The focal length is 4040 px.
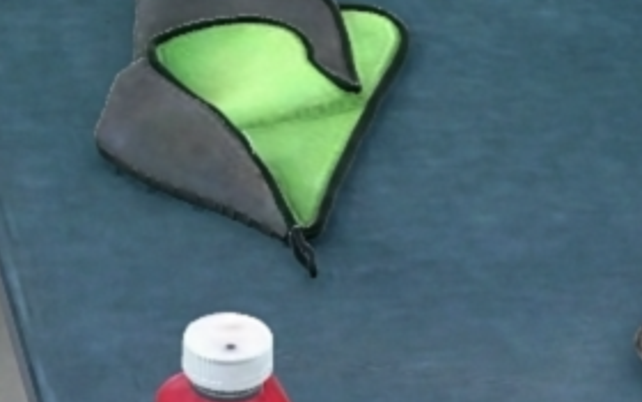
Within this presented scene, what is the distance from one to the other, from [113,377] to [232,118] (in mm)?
266

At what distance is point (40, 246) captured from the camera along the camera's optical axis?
7.446ft

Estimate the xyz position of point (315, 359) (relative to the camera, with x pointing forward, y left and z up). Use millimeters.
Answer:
(2178, 3, -85)

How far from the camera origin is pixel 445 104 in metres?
2.423

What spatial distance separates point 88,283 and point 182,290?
0.052 m

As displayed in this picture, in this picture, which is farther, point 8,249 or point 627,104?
point 627,104

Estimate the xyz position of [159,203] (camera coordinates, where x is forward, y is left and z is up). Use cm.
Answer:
(231.4, 9.2, -0.1)

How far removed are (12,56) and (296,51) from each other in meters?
0.178

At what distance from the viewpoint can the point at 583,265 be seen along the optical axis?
2269 millimetres

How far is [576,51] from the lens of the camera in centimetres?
248.5

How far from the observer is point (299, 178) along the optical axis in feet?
7.626

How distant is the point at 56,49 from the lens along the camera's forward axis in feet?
8.096

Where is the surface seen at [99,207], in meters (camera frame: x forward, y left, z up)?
(2.308, 0.126, -0.004)

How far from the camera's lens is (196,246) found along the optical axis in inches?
89.54

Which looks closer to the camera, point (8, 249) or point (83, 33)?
point (8, 249)

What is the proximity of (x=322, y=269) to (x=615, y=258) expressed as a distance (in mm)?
167

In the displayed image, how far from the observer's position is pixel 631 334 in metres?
2.209

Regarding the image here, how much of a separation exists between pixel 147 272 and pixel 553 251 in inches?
9.06

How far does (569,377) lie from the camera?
85.41 inches

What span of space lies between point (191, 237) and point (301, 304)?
92mm
